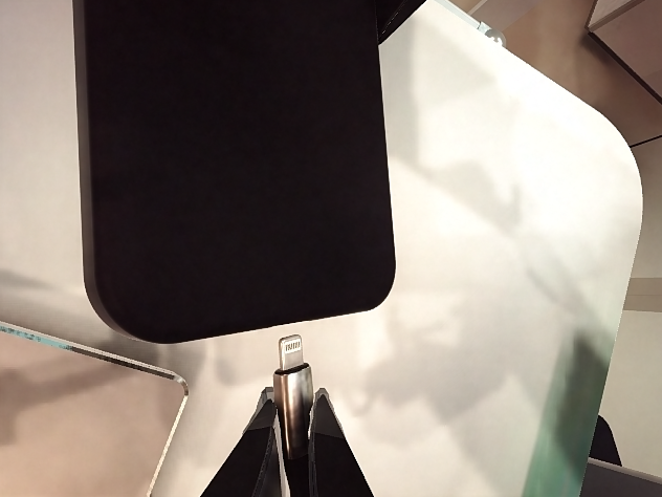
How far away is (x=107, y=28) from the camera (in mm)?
76

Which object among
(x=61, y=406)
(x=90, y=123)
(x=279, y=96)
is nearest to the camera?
(x=90, y=123)

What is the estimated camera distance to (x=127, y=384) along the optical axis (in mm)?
135

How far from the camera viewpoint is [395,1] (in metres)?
0.129

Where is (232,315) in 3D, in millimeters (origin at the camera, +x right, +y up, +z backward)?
(-20, -13, -88)

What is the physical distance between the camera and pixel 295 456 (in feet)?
0.325

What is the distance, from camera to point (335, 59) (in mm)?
117

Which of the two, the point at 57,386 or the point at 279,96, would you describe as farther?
the point at 57,386

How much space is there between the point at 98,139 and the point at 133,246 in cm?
1.9

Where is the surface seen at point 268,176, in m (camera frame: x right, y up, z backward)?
(-0.014, 0.016, -0.098)

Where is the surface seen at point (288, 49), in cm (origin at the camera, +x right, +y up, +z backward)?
(-1.0, 4.7, -10.5)

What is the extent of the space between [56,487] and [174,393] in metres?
0.039

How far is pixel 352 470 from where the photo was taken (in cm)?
7.9

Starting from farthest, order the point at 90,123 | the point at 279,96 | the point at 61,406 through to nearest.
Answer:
1. the point at 61,406
2. the point at 279,96
3. the point at 90,123

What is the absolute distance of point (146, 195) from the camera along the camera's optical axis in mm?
78

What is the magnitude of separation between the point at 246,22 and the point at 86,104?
0.132 feet

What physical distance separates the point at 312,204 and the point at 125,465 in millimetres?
99

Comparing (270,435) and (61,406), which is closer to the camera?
(270,435)

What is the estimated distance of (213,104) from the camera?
3.53 inches

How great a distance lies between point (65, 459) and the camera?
0.128 meters

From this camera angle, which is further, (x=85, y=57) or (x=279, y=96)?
(x=279, y=96)

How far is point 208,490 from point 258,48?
8.9cm

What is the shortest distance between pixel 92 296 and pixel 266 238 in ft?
0.115
